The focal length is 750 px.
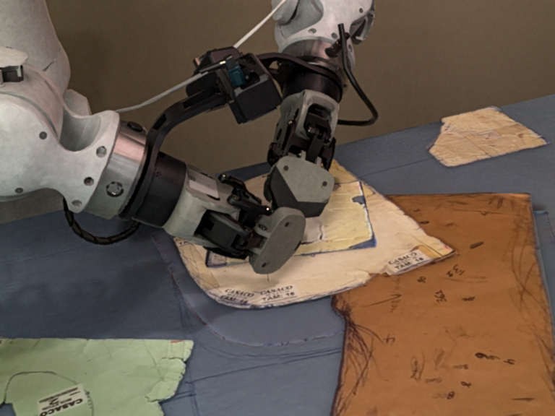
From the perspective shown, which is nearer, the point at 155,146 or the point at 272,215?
the point at 155,146

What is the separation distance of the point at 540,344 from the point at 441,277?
0.368ft

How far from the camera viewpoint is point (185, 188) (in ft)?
1.86

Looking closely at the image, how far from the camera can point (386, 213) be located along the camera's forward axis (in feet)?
2.43

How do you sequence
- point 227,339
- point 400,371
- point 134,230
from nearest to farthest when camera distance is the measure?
point 400,371 → point 227,339 → point 134,230

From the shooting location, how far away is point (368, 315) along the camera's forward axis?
0.60m

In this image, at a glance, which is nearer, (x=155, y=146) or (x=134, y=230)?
(x=155, y=146)

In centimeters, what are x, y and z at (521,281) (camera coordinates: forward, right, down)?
(61.1, 19.9, 6.0)

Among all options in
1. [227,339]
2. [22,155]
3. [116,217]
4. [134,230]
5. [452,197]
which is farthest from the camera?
[116,217]

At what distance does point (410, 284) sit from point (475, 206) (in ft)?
0.48

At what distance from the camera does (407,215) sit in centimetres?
73.1

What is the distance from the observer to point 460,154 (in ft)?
2.79

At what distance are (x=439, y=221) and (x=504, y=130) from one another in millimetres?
235

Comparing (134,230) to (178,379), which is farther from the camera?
(134,230)

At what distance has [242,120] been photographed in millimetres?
563

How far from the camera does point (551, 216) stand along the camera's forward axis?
2.313 ft

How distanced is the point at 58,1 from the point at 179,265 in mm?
1900

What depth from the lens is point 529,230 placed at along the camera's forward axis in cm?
68.0

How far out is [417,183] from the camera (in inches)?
31.60

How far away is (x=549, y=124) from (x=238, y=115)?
1.599 ft

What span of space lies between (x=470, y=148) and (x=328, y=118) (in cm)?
22.3

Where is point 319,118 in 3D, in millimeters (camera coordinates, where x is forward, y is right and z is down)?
(700, 39, -84)

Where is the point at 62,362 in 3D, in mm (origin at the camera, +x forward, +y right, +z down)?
(600, -172, 124)
